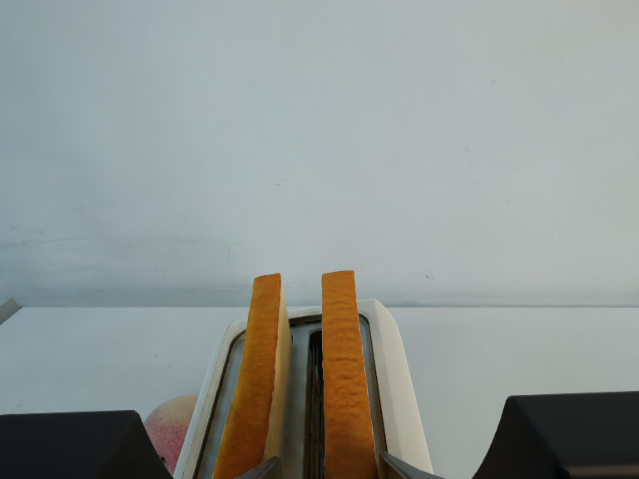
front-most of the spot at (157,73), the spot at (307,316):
the spot at (307,316)
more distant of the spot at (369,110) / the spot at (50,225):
the spot at (50,225)
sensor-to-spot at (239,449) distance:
14 centimetres
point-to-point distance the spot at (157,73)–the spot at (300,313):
31 centimetres
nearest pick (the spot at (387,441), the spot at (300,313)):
the spot at (387,441)
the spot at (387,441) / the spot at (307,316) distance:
10 centimetres
